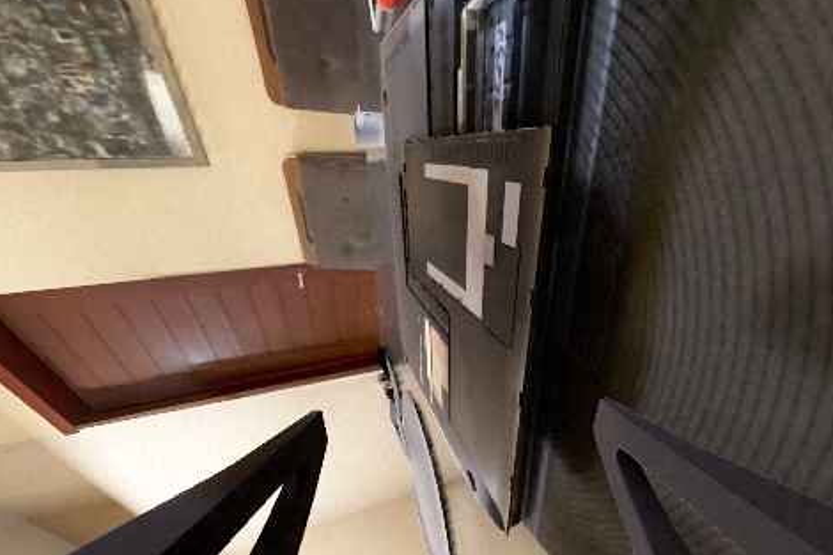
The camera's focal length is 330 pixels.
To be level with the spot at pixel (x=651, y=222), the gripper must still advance 3.1cm.
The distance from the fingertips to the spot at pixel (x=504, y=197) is 9.4cm.
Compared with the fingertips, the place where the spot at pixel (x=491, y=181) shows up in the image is higher.
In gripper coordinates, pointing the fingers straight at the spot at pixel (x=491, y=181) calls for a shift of 1.6cm to the right and 6.7cm up.
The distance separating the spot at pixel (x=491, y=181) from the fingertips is 10.4cm.
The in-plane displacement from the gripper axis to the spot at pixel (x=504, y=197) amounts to 2.1cm to the right and 6.1cm up.
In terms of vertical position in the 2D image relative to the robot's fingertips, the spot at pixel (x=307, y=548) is further down.
